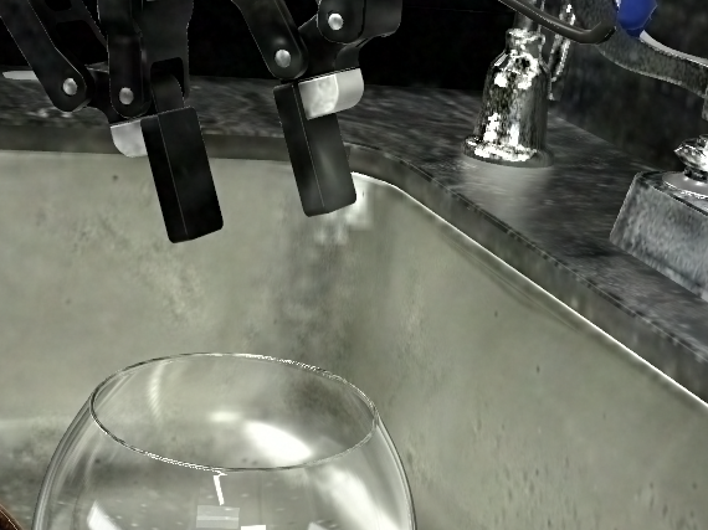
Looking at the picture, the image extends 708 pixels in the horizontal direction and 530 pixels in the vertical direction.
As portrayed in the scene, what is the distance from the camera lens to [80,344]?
73.1cm

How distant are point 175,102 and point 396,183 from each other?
0.190 metres

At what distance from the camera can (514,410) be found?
0.623 metres

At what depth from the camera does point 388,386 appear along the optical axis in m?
0.721

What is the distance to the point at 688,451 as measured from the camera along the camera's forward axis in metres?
0.521

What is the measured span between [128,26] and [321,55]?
57 millimetres

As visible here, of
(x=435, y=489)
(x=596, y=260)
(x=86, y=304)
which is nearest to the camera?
(x=596, y=260)

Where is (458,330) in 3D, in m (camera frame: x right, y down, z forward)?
(0.038, 0.024, 0.664)

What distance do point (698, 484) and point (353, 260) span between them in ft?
0.828

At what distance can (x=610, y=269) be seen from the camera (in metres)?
0.596

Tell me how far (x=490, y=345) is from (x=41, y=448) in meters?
0.197

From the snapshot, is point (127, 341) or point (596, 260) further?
point (127, 341)

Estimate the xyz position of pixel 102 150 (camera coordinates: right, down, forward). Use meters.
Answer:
(-0.096, -0.044, 0.712)

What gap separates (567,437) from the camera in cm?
58.9

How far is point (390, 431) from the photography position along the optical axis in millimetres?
717

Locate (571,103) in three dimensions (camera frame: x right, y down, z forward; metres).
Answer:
(0.098, -0.073, 0.834)

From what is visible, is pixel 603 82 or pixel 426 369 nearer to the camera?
pixel 426 369

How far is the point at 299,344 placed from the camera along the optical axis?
2.477 feet

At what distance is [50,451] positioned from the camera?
0.730 metres

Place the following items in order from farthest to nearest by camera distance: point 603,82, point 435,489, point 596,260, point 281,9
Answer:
point 603,82, point 435,489, point 596,260, point 281,9

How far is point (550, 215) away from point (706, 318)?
11.4cm

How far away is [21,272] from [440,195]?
0.543 feet

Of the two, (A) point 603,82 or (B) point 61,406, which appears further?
(A) point 603,82
